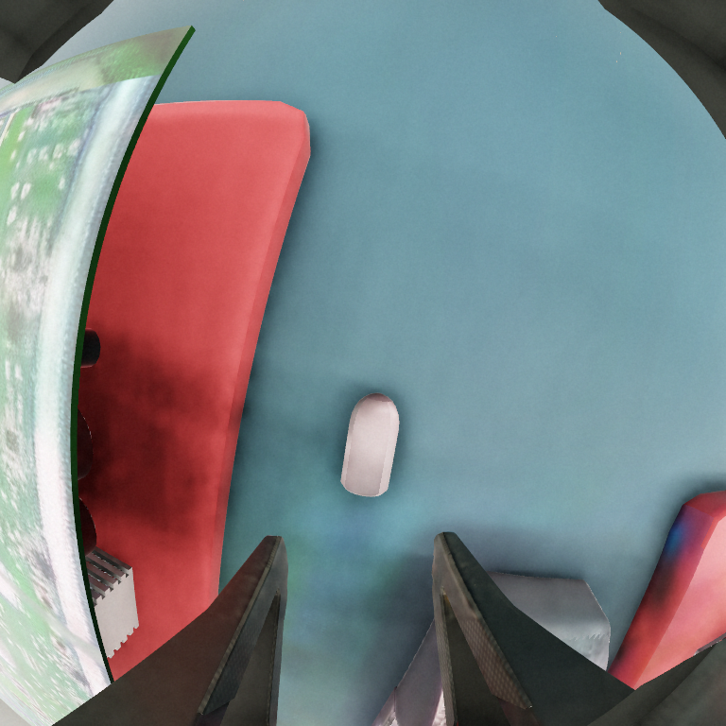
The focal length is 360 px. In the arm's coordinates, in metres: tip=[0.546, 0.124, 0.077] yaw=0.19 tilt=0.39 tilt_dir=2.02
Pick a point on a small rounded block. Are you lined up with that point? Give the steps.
Small rounded block: pixel (373, 427)
Spot straight below the gripper: (369, 496)
Offset right in the image ≈ 0.003 m
Offset up in the image ≈ 0.031 m
Image right, in the arm's axes = (cos(yaw), sin(yaw)) = (cos(0.19), sin(0.19)) = (0.982, 0.189)
Image up, in the arm's axes = (-sin(yaw), cos(yaw)) = (-0.189, 0.982)
Move = offset right × image right + offset up × image up = 0.003 × (0.982, 0.189) + 0.031 × (-0.189, 0.982) = (-0.003, 0.031) m
Goal = tip + move = (0.546, 0.124) + (-0.003, 0.031) = (0.543, 0.155) m
Distance to move = √((-0.003)² + 0.031²) = 0.031 m
Lined up (within 0.02 m)? 0.031 ≥ 0.02, so no
